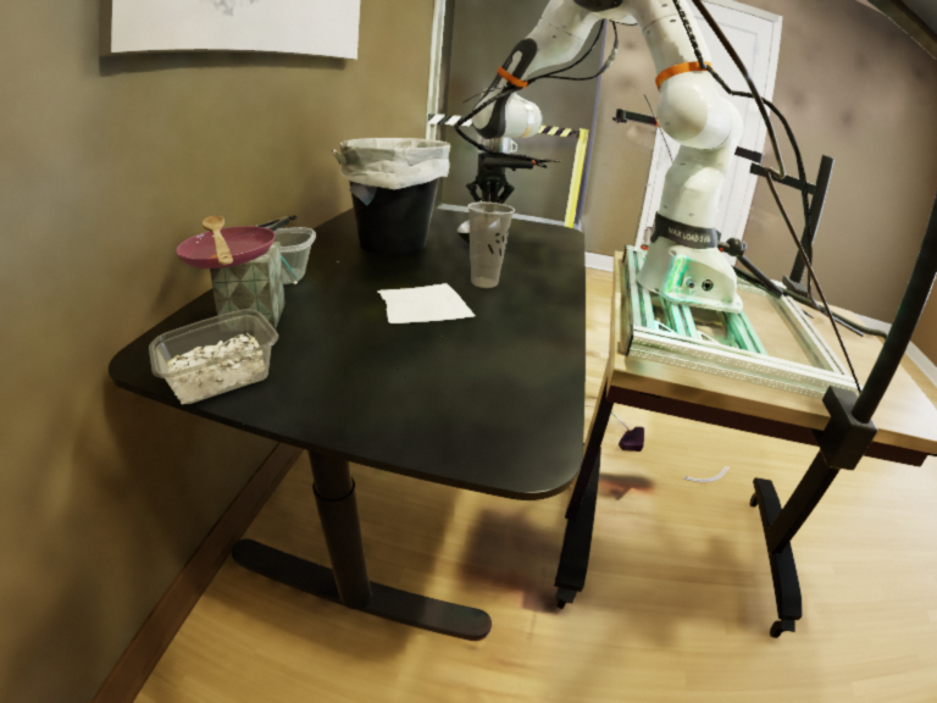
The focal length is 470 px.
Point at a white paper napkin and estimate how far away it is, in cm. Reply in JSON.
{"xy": [412, 308], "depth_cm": 89.9}
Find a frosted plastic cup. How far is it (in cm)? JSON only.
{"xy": [488, 231], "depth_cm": 92.5}
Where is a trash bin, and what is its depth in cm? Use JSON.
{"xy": [400, 193], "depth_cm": 105.0}
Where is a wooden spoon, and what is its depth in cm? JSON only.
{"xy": [223, 253], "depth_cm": 66.9}
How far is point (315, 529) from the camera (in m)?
1.23
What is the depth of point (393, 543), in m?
1.22
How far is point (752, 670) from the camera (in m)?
0.86
